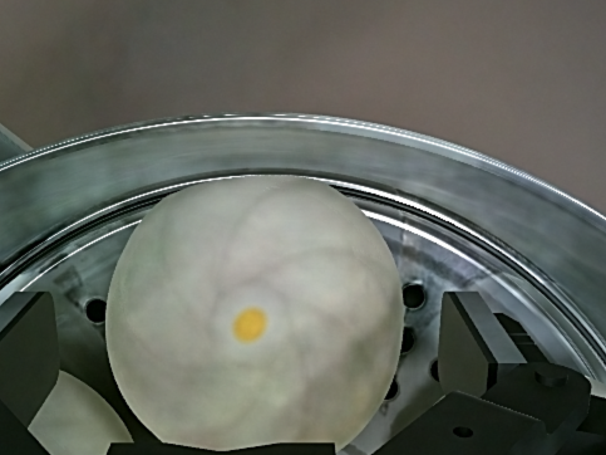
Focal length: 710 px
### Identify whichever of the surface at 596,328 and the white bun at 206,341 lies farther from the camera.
surface at 596,328

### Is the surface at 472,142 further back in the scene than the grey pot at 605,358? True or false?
true

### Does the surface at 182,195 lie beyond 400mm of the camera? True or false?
false

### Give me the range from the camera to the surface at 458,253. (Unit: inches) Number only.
8.4

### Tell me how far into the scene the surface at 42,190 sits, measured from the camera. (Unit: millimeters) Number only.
154

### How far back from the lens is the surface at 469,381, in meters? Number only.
0.131

